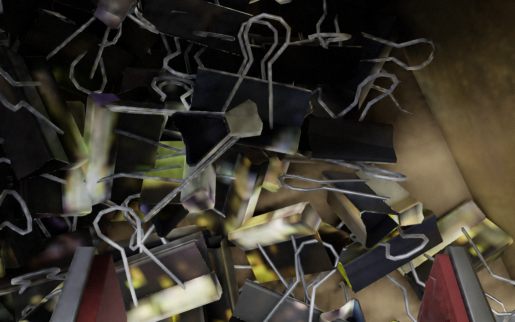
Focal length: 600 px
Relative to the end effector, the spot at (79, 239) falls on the left.
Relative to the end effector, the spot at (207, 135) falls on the left.
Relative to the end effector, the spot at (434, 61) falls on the right.
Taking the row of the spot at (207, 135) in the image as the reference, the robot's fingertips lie below it.
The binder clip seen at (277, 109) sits 8.5 inches from the camera.
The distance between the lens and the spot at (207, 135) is 7.1 inches.
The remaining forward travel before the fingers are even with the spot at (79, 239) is 3.1 inches.
